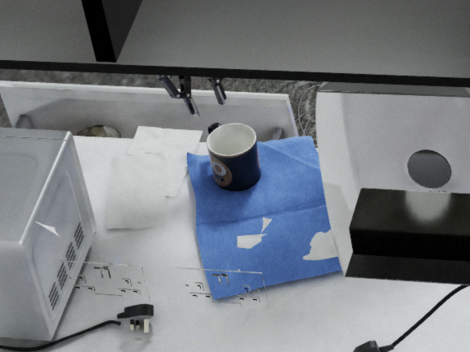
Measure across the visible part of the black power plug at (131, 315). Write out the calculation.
Physical size ~ 5.3 cm
Endpoints: (119, 313), (149, 318)
Size in the image = sqrt((149 - 119)**2 + (318 - 313)**2) = 30 px
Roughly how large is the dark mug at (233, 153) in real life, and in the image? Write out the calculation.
Physical size ~ 12.4 cm
Endpoints: (229, 123), (238, 190)
Size in the image = sqrt((238 - 229)**2 + (190 - 123)**2) = 68 px
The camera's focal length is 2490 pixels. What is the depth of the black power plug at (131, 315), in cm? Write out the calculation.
Distance from the camera = focal length * physical size / size in the image = 2490 * 5.3 / 30 = 439.9 cm
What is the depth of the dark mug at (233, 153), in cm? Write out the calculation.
Distance from the camera = focal length * physical size / size in the image = 2490 * 12.4 / 68 = 454.1 cm
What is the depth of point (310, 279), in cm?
433.6
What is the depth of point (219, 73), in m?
3.71
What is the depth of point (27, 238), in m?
4.17
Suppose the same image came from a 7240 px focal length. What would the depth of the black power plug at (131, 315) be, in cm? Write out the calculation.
Distance from the camera = focal length * physical size / size in the image = 7240 * 5.3 / 30 = 1279.1 cm
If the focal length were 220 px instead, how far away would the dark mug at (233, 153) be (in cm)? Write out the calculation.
Distance from the camera = focal length * physical size / size in the image = 220 * 12.4 / 68 = 40.1 cm
